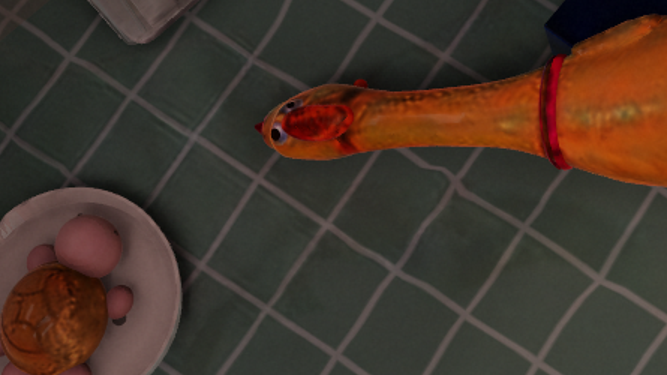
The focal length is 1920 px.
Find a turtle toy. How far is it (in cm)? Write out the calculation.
Position in the image: (50, 342)
Opposite edges: (15, 284), (104, 331)
Size in the image = √((104 − 15)² + (331 − 284)²) = 101 px
True size ≈ 4.5 cm
Depth = focal length × true size ÷ size in the image = 1920 × 4.5 ÷ 101 = 85.5 cm
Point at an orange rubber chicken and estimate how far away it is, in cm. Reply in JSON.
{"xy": [622, 116], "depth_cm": 78.4}
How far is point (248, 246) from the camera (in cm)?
87.8
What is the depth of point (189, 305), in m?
0.873
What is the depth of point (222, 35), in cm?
91.2
